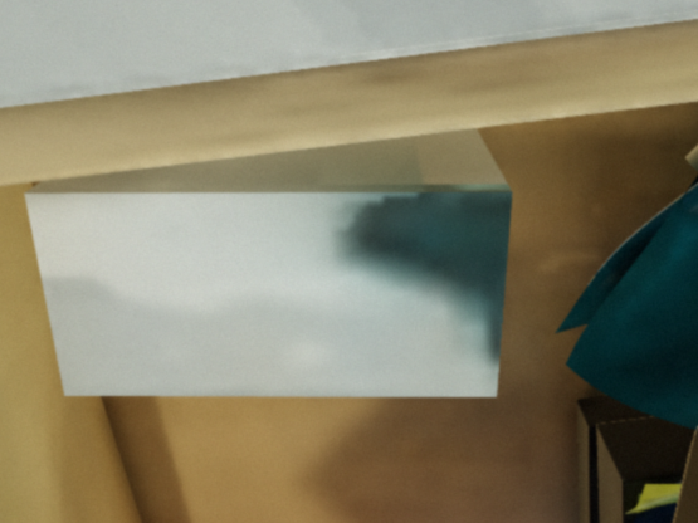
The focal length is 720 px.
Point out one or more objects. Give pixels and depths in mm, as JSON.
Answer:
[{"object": "yellow band", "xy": [652, 492], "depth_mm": 156}]

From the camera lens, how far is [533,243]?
190mm

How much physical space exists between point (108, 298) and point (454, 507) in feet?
0.498

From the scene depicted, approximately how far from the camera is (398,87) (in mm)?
93

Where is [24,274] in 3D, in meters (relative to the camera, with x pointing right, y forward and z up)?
(-0.079, 0.178, -0.003)

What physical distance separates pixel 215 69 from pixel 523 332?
0.154 meters

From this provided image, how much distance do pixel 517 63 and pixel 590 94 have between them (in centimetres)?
1.1

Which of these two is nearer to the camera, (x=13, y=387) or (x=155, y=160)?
(x=155, y=160)

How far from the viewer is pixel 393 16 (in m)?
0.062

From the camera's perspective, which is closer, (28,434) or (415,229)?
(415,229)

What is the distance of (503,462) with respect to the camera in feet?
0.722

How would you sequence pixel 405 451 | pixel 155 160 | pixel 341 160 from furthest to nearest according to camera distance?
pixel 405 451, pixel 341 160, pixel 155 160

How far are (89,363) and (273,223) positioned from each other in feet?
0.132

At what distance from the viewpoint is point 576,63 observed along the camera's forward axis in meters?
0.091

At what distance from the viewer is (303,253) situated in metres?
0.111

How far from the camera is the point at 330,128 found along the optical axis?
0.314 ft

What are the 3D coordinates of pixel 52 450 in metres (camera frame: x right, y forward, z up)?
(-0.074, 0.182, -0.047)

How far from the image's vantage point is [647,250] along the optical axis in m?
0.109
